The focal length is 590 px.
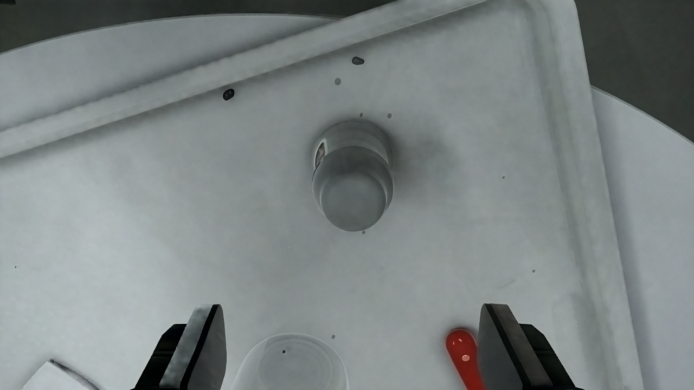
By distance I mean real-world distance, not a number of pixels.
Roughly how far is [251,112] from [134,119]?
0.204 feet

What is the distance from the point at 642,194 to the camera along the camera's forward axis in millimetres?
333

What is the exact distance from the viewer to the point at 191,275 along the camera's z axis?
34.4 cm

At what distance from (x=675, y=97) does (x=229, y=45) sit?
980 millimetres

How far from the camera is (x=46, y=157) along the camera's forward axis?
1.052 ft

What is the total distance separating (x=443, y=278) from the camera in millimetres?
345

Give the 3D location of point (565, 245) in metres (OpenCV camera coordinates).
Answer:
(0.125, 0.029, 0.337)

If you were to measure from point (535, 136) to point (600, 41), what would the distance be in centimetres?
80.3

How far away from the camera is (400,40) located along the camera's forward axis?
300 millimetres

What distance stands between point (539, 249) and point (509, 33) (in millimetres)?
124

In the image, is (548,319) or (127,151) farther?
(548,319)

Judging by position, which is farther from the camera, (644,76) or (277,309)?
(644,76)

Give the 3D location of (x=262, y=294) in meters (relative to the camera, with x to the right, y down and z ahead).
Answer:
(-0.050, 0.059, 0.348)

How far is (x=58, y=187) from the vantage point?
12.85 inches

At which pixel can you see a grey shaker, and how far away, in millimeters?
[338, 164], 261 millimeters

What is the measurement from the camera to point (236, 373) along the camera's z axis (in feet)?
1.202

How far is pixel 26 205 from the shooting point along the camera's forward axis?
330 mm

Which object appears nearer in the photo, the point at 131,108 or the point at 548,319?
the point at 131,108
